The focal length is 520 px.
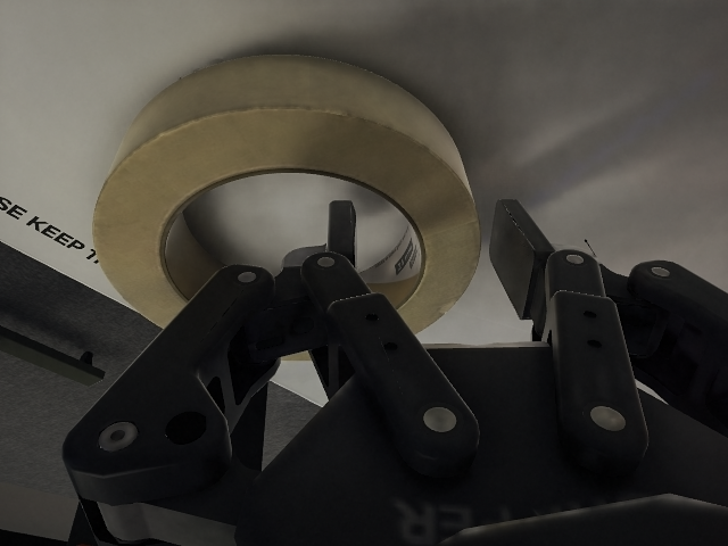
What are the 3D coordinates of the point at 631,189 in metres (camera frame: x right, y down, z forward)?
(0.093, -0.029, 0.181)

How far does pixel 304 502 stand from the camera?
0.073 m

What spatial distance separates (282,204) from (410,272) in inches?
1.94

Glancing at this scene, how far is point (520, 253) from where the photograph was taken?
0.479ft

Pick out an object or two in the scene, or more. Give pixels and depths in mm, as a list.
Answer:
- cream tape roll [207,126]: 122 mm

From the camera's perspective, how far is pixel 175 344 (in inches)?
3.85

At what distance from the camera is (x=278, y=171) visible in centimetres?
13.3

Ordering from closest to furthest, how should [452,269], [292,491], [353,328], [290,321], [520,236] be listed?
[292,491], [353,328], [290,321], [520,236], [452,269]

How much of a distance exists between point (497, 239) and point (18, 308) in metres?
1.575

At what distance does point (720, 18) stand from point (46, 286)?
4.946ft

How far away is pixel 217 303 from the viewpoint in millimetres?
110

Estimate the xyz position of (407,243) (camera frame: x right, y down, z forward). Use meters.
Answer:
(0.016, -0.010, 0.185)

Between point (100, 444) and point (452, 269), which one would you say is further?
point (452, 269)

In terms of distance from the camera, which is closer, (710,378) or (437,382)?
(437,382)

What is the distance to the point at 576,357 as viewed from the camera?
0.090 metres

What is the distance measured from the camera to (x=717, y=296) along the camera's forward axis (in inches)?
4.49

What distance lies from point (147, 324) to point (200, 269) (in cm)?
143.1

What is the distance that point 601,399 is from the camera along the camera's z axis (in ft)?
0.267
